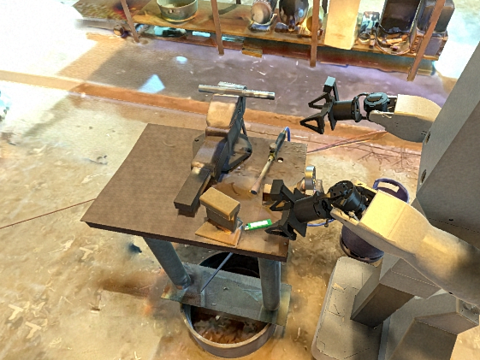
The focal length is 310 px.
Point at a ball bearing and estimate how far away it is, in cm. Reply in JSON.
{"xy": [310, 185], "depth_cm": 80.4}
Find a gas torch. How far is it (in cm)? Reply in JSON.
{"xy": [281, 138], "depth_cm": 111.0}
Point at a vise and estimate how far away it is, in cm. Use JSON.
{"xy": [223, 111], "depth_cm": 101.2}
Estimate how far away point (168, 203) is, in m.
0.945
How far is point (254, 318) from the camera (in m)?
1.444
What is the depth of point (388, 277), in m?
0.951
